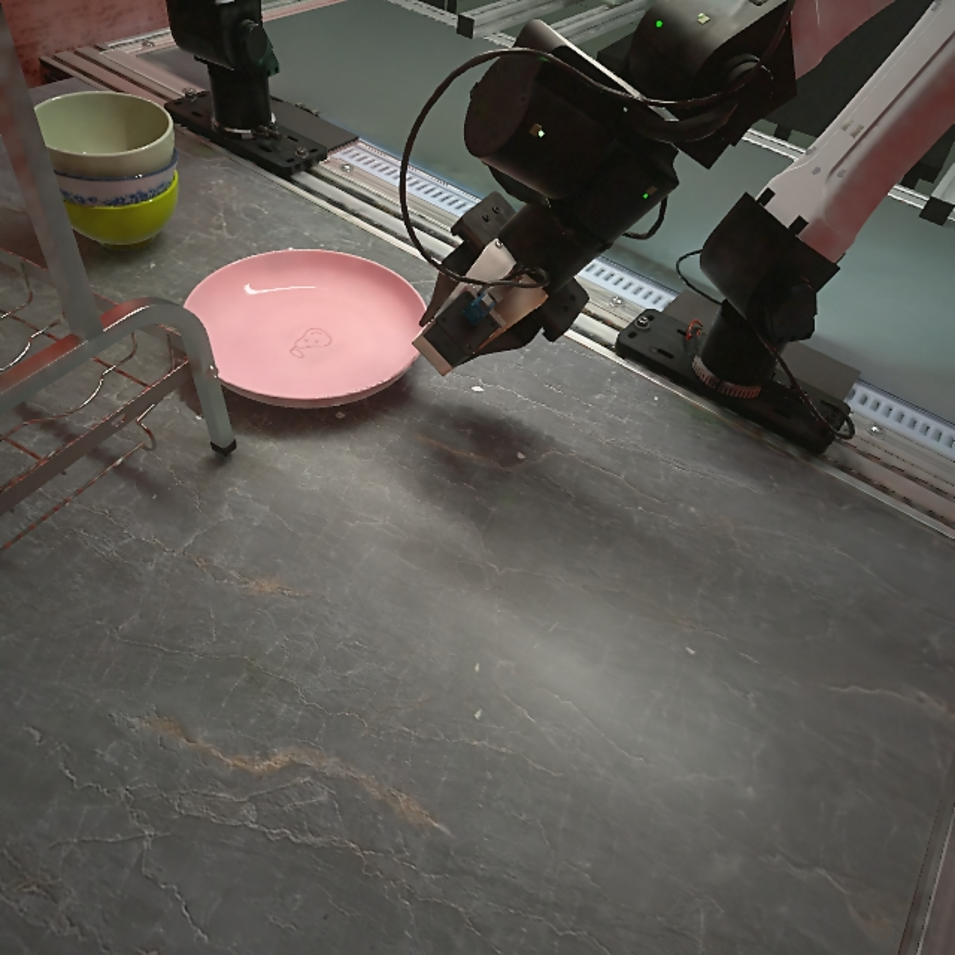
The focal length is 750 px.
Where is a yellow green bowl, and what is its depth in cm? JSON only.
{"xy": [102, 223], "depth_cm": 63.3}
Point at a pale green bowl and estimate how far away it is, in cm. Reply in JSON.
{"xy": [85, 133], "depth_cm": 66.8}
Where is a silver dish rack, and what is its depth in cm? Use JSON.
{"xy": [196, 363], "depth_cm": 46.3}
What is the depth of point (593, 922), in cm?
36.5
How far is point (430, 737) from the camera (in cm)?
41.7
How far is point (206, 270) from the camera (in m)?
0.680
